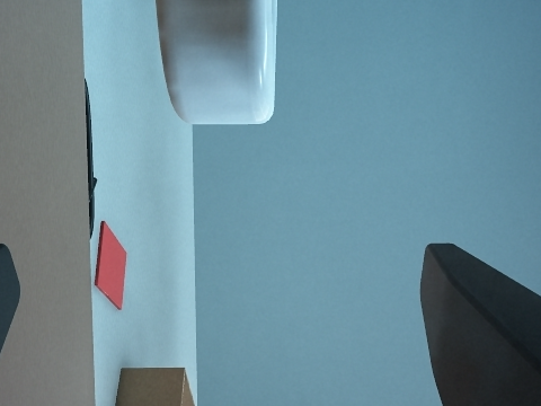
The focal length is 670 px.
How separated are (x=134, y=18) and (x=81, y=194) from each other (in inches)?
13.38

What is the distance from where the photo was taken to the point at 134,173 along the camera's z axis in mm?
816

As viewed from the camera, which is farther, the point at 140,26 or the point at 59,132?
the point at 140,26

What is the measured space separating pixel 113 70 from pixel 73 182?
0.712 feet

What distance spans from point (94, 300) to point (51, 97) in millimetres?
227

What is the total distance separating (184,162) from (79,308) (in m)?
0.690

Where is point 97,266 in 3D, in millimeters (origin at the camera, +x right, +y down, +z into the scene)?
(-164, 61, 645)

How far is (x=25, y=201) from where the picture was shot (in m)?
0.438

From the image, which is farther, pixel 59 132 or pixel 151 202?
pixel 151 202

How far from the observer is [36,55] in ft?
1.508

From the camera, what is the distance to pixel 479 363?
0.077 m

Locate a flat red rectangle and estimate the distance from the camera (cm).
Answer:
(108, 247), 67.7 cm

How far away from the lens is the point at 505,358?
0.069m

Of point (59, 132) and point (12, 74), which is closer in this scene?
point (12, 74)

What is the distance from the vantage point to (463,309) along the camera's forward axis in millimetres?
81

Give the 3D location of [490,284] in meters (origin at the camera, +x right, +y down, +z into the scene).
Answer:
(0.027, 0.010, 0.082)

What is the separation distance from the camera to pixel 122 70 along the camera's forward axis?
757 millimetres

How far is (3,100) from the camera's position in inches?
15.98
